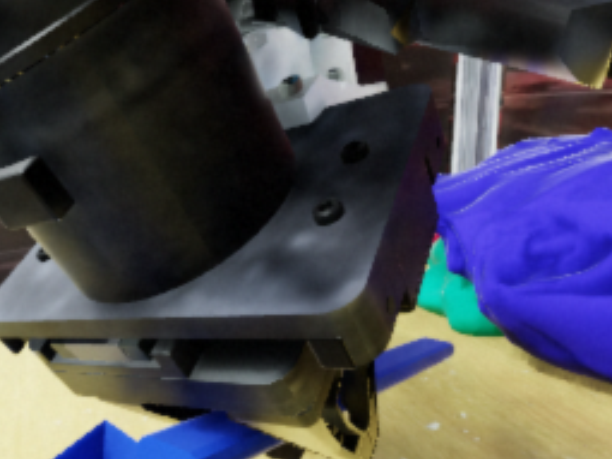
What's the depth to the spot at pixel (190, 294)? Answer in meters. Return JSON.
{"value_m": 0.098}

Which one's further back, the spot at pixel (560, 70) or the spot at pixel (543, 243)? Return JSON.
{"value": "spot at pixel (543, 243)"}

need distance the spot at pixel (255, 306) to the spot at pixel (543, 243)
Answer in meters. Return JSON.
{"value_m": 0.309}

i need the depth for the spot at pixel (373, 229)
Answer in meters. Return JSON.
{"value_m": 0.093}

How far into the scene is the spot at pixel (255, 306), counting from the camera? Answer in meters. Return JSON.
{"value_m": 0.088}

